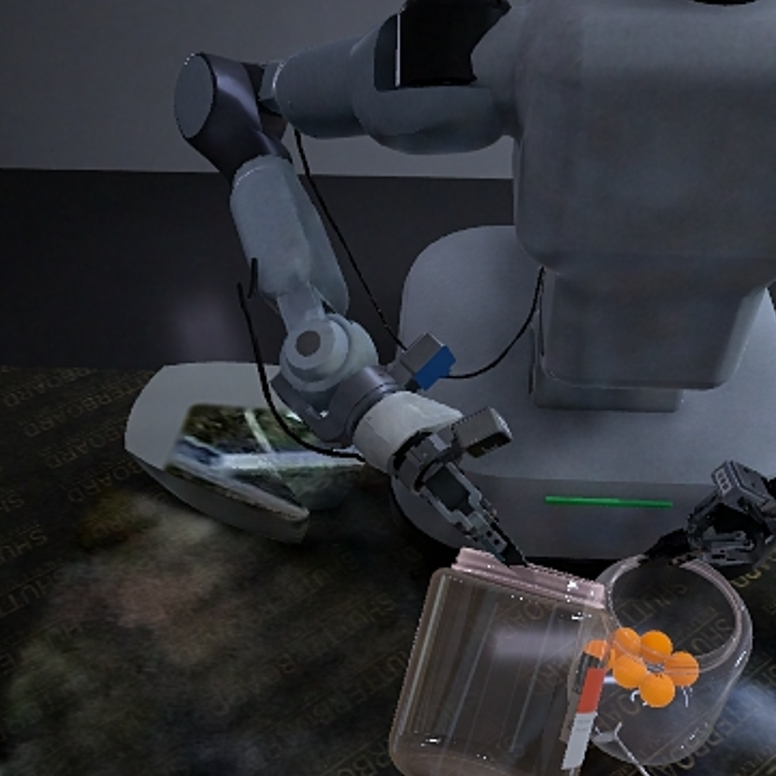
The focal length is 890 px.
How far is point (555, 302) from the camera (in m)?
0.90
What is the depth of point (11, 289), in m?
1.78
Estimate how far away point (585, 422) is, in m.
1.16
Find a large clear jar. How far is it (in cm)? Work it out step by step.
Location: (527, 652)
Edges: (408, 660), (594, 709)
Size in the image = √((594 − 408)² + (709 − 660)²) = 192 px
True size ≈ 17.0 cm
Depth = focal length × true size / size in the image = 890 × 17.0 / 192 = 78.8 cm
